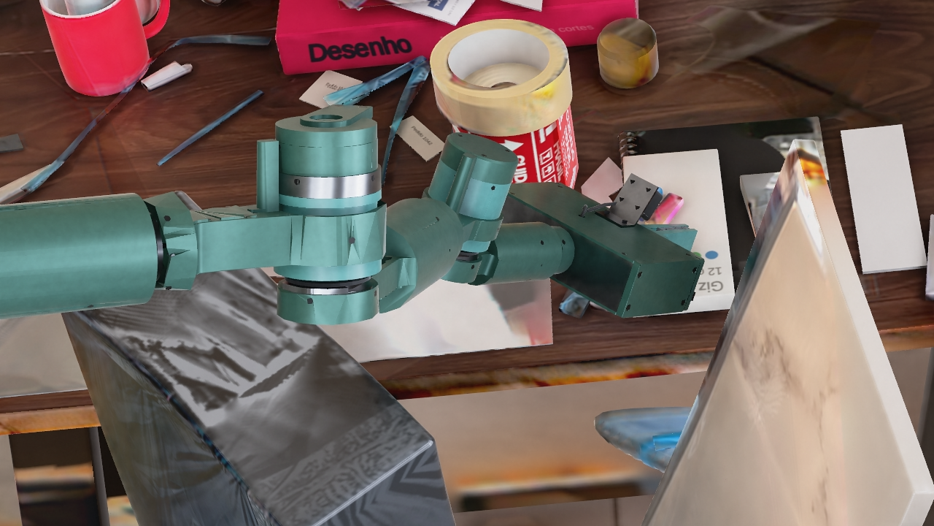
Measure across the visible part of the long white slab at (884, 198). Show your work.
Physical size ≈ 5.3 cm
Edges: (851, 204), (914, 194)
Size in the image = √((914 − 851)² + (204 − 194)²) = 64 px
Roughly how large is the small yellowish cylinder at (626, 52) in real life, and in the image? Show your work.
Physical size ≈ 6.4 cm
Edges: (624, 18), (630, 88)
Size in the image = √((630 − 624)² + (88 − 18)²) = 70 px
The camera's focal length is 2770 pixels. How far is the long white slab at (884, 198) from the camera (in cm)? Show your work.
Depth = focal length × physical size ÷ size in the image = 2770 × 5.3 ÷ 64 = 229.4 cm
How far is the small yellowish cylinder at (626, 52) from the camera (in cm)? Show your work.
Depth = focal length × physical size ÷ size in the image = 2770 × 6.4 ÷ 70 = 253.3 cm
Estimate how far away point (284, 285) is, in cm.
169.3
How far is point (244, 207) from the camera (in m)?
1.691
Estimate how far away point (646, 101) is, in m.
2.421
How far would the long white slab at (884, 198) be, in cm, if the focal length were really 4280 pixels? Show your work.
Depth = focal length × physical size ÷ size in the image = 4280 × 5.3 ÷ 64 = 354.4 cm
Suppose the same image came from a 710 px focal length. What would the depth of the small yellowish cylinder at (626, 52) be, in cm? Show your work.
Depth = focal length × physical size ÷ size in the image = 710 × 6.4 ÷ 70 = 64.9 cm
